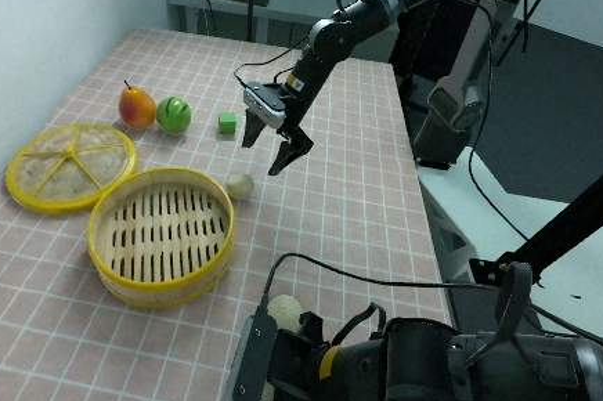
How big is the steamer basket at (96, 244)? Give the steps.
True size ~ 21.7 cm
Edge pixels: (87, 237), (233, 237)
Size in pixels = 233 - 87 = 146 px
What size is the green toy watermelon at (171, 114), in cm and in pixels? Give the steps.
True size ~ 7.3 cm
Edge pixels: (156, 107), (189, 123)
Size in pixels = sqrt((189 - 156)**2 + (123 - 107)**2) = 37 px
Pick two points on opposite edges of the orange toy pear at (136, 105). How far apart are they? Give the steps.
True size ~ 8.0 cm
Edge pixels: (127, 125), (144, 91)
Size in pixels = sqrt((144 - 127)**2 + (125 - 91)**2) = 38 px
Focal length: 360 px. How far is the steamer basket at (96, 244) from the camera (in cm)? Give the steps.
Distance from the camera = focal length * true size / size in pixels = 360 * 21.7 / 146 = 53.5 cm
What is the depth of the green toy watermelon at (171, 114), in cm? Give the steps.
Distance from the camera = focal length * true size / size in pixels = 360 * 7.3 / 37 = 71.0 cm
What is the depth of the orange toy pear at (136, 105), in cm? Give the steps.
Distance from the camera = focal length * true size / size in pixels = 360 * 8.0 / 38 = 75.8 cm
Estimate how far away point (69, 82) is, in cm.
83.6
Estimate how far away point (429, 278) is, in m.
0.592
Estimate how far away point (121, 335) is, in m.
0.486
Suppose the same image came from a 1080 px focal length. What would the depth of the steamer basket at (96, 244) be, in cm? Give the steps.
Distance from the camera = focal length * true size / size in pixels = 1080 * 21.7 / 146 = 160.5 cm
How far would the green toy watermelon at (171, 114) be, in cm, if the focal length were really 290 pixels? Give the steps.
Distance from the camera = focal length * true size / size in pixels = 290 * 7.3 / 37 = 57.2 cm
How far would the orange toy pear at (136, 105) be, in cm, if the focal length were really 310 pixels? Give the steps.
Distance from the camera = focal length * true size / size in pixels = 310 * 8.0 / 38 = 65.3 cm
